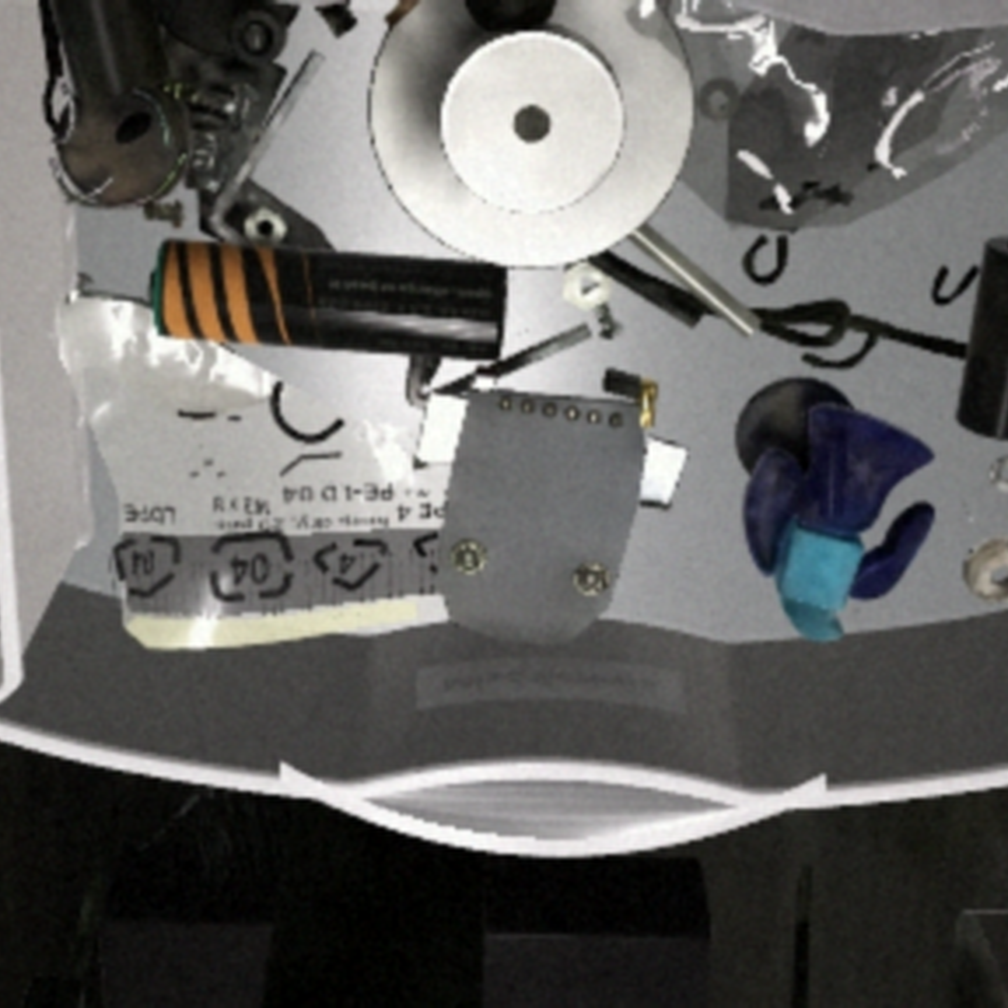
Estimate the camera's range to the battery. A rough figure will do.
0.28 metres
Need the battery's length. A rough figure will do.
0.05 metres
